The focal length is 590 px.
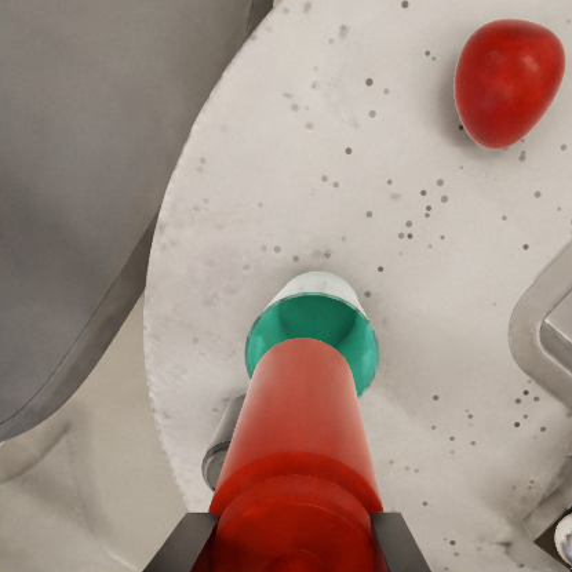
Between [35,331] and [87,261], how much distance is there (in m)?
0.061

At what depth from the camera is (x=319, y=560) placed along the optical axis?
0.321 feet

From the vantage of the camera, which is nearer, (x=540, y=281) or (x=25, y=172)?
(x=540, y=281)

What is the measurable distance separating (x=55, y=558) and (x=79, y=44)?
923 millimetres

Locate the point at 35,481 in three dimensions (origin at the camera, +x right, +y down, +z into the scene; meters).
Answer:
(-0.409, 0.322, 0.956)

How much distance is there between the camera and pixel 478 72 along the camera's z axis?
0.214 m

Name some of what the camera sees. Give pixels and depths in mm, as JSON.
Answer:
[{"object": "red squeeze bottle", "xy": [306, 393], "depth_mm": 137}, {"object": "red fruit", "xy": [525, 55], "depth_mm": 205}]

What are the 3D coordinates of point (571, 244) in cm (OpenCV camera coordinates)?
(12.6, -1.8, 25.5)

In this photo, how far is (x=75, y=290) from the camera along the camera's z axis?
37.4 centimetres

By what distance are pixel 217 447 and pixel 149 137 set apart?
19.5 centimetres

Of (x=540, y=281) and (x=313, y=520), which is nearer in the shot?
(x=313, y=520)

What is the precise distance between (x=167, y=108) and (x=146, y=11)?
4.9cm

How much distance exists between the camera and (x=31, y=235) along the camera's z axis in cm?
36.9

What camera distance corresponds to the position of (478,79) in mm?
214

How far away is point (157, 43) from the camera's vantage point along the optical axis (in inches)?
13.39

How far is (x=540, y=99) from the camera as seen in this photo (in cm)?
21.3

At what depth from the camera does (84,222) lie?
36.4 cm

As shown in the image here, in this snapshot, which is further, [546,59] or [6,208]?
[6,208]
